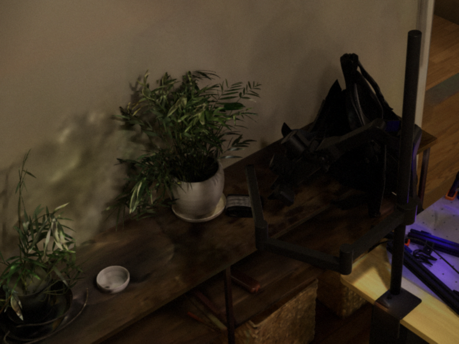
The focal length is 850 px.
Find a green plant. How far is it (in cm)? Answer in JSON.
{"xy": [185, 181], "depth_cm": 243.8}
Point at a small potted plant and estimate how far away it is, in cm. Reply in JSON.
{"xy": [36, 281], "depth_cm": 230.5}
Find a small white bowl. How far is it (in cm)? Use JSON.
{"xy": [116, 277], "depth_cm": 242.4}
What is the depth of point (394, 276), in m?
2.092
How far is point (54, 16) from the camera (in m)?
2.140
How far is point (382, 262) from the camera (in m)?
2.234
